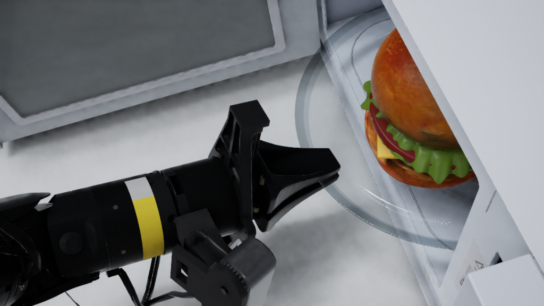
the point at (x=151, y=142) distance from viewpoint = 58 cm
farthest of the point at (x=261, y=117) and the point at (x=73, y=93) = The point at (x=73, y=93)
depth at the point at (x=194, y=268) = 35 cm
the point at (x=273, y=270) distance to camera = 34 cm
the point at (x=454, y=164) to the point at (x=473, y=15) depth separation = 10 cm
